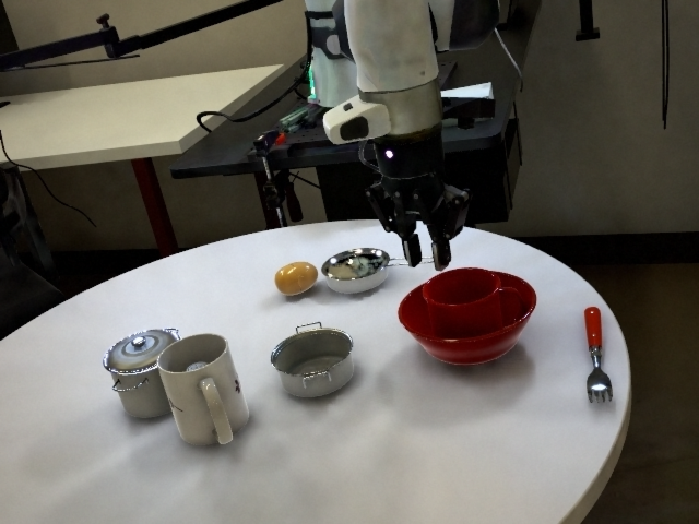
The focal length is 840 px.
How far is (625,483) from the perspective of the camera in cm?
178.1

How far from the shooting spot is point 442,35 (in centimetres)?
92.6

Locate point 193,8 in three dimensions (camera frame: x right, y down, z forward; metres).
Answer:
(-0.498, -0.812, 2.682)

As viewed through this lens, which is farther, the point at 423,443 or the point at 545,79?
the point at 545,79

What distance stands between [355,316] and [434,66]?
1.250 ft

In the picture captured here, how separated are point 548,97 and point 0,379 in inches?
71.08

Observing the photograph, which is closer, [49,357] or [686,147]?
[49,357]

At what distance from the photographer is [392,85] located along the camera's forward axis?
2.825 ft

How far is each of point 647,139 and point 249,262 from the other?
152.9 centimetres

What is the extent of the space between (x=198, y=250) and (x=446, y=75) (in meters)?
0.625

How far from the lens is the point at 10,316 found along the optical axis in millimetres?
1960

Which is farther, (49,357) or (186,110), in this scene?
(186,110)

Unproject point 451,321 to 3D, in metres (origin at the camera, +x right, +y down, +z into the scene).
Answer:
(0.116, 0.068, 0.952)

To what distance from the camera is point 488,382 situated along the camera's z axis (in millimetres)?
938

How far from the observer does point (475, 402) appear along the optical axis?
91.0 centimetres

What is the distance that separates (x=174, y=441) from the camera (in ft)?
3.118

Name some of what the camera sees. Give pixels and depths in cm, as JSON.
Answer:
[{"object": "open steel pot", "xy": [331, 360], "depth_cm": 103.9}, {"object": "white mug", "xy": [216, 416], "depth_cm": 87.5}, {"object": "lid", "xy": [145, 345], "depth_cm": 100.4}, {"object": "steel pan", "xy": [372, 281], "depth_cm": 118.2}, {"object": "red bowl", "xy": [475, 352], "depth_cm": 93.8}]

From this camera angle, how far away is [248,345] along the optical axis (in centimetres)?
111.4
